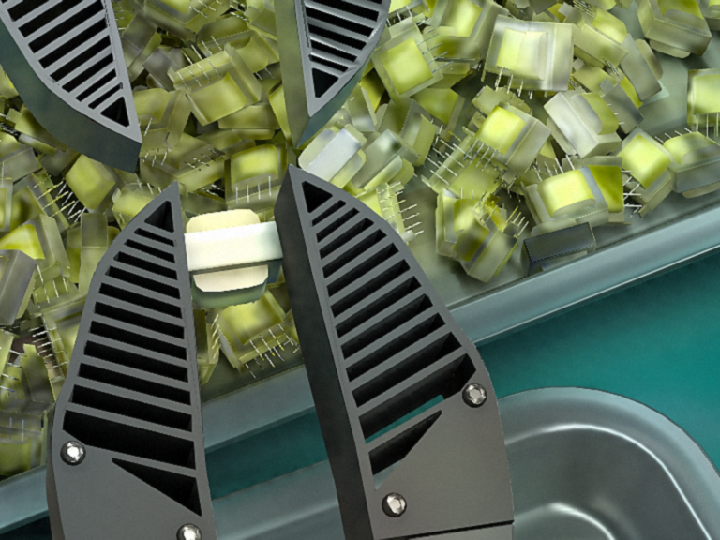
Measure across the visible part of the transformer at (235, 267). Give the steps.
True size ≈ 1.6 cm
Edge pixels: (228, 211), (241, 304)
Size in pixels = √((241 − 228)² + (304 − 211)²) = 94 px
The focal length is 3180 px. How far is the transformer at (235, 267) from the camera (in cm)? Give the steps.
Depth = focal length × true size ÷ size in pixels = 3180 × 1.6 ÷ 94 = 54.1 cm
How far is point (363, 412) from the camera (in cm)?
48.6
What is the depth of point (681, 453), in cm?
76.2
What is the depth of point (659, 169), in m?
0.821
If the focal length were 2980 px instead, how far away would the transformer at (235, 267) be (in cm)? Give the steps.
Depth = focal length × true size ÷ size in pixels = 2980 × 1.6 ÷ 94 = 50.7 cm
